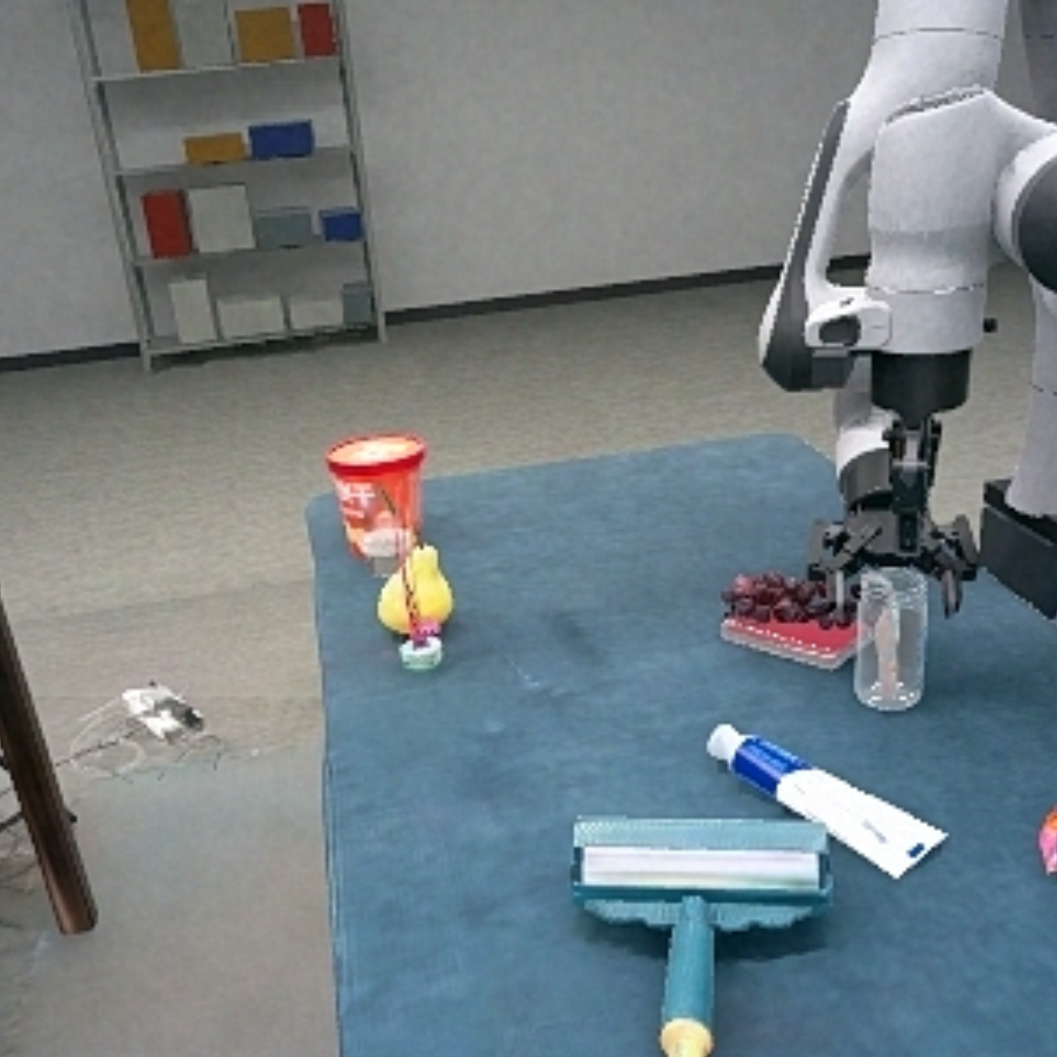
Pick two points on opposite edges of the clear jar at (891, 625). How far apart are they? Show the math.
Actual size ≈ 12.4 cm
Opposite edges: (887, 710), (895, 567)
Size in pixels = √((895 - 887)² + (710 - 567)²) = 143 px
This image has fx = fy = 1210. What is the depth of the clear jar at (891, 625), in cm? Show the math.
Depth = focal length · actual size / size in pixels = 1210 · 12.4 / 143 = 104.9 cm
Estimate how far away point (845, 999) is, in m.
0.752
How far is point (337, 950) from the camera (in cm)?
83.4
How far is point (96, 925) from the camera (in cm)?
209.0
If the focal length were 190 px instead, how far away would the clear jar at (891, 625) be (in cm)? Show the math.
Depth = focal length · actual size / size in pixels = 190 · 12.4 / 143 = 16.5 cm
